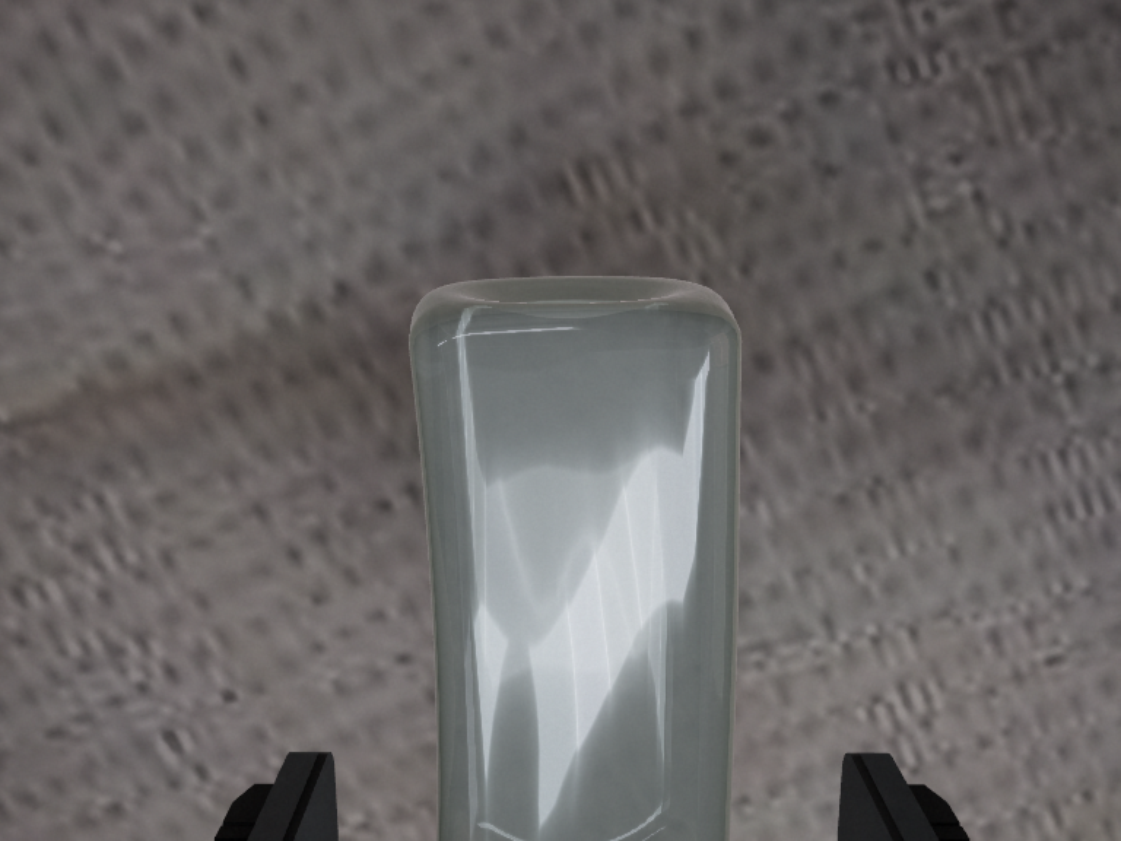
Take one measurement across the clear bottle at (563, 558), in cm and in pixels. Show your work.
Real size ~ 5.3 cm
Edges: (428, 558), (738, 558)
Size in pixels = 738 - 428 = 310 px
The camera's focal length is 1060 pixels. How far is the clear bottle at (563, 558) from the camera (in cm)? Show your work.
Depth = focal length * real size / size in pixels = 1060 * 5.3 / 310 = 18.1 cm
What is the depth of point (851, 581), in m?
0.24
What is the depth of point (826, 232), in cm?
22.5
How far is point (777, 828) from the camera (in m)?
0.26
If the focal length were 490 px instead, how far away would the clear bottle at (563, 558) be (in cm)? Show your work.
Depth = focal length * real size / size in pixels = 490 * 5.3 / 310 = 8.4 cm
